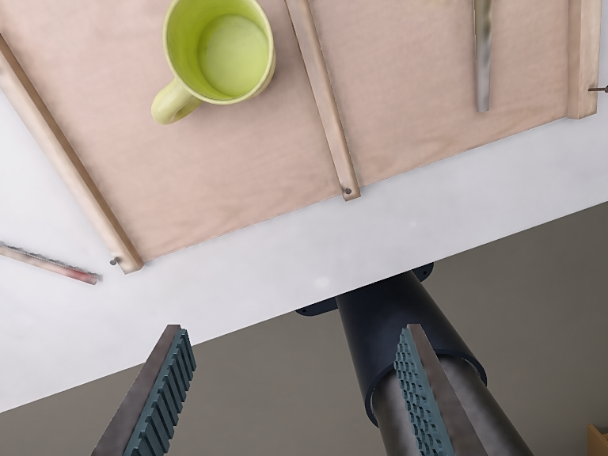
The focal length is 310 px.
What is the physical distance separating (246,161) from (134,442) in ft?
0.982

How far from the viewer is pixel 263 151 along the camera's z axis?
1.149 ft

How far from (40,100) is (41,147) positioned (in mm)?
46

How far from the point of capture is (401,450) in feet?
1.027

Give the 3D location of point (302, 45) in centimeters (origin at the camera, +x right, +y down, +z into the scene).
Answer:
(-0.2, -17.3, 29.9)

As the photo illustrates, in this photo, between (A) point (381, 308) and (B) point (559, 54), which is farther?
(A) point (381, 308)

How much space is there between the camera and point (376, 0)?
30.1cm

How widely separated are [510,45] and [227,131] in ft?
1.008

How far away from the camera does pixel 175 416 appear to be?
0.109 meters

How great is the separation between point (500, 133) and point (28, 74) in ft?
1.632

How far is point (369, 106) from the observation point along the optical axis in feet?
1.113

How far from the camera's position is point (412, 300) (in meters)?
0.453

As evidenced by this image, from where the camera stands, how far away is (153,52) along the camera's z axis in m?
0.305

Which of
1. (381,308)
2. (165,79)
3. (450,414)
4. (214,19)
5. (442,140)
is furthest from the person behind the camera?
(381,308)

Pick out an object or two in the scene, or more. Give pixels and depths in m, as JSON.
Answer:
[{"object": "thin stick", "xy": [24, 257], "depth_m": 0.376}, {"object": "yellow-green mug", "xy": [241, 57], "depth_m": 0.308}]

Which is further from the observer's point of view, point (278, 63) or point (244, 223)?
point (244, 223)

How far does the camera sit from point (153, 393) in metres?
0.098

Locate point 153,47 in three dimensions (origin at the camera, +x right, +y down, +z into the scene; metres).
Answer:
(-0.145, -0.174, 0.303)
